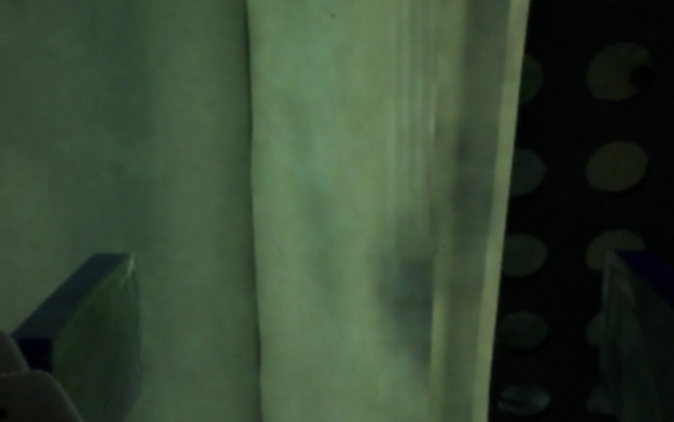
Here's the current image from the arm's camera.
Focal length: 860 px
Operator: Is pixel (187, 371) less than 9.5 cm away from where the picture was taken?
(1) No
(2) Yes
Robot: (1) No
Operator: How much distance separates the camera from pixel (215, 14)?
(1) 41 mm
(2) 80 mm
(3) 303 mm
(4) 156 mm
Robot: (4) 156 mm
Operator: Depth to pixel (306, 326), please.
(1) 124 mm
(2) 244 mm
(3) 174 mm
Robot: (3) 174 mm
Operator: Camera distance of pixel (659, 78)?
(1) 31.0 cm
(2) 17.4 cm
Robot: (2) 17.4 cm
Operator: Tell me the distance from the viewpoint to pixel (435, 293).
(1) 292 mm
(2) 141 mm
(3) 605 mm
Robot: (2) 141 mm
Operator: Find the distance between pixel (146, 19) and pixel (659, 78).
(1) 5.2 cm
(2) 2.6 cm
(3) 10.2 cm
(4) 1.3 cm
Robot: (3) 10.2 cm
